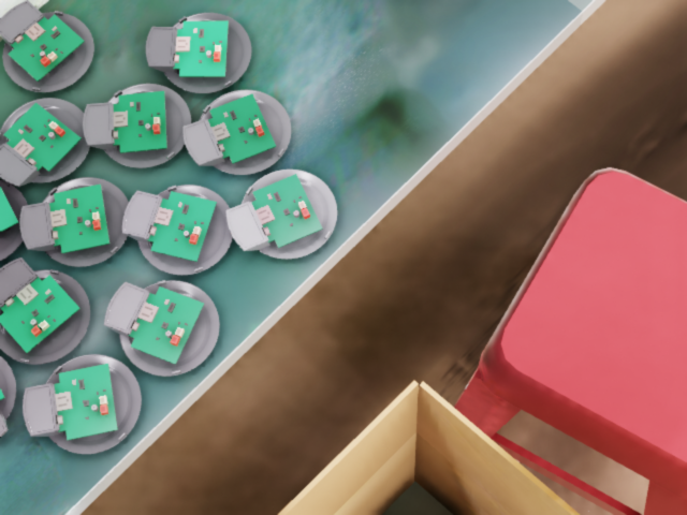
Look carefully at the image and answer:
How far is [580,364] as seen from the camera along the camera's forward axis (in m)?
1.427

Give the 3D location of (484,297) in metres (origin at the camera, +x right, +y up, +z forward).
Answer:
(0.210, -0.060, 1.930)

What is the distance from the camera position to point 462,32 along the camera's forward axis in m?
1.259

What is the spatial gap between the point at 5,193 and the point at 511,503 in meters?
0.567

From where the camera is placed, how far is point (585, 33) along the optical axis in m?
2.087

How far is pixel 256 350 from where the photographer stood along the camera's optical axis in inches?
75.41

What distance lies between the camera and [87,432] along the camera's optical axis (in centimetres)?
111.3

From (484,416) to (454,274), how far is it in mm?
401

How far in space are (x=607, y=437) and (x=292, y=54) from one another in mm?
545

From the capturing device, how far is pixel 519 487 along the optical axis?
3.913ft

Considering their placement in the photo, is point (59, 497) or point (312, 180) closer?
point (59, 497)

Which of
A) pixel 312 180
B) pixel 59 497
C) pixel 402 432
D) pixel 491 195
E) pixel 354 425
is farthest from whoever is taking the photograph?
pixel 491 195

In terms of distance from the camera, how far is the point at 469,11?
126.7 centimetres

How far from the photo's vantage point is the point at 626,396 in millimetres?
1412

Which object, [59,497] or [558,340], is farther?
[558,340]

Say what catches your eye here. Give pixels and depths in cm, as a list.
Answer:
- circuit board module (68, 42): 125.6 cm

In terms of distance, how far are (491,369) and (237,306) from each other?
1.323 ft

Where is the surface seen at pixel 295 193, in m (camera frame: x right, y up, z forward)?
(-0.044, 0.058, 1.187)
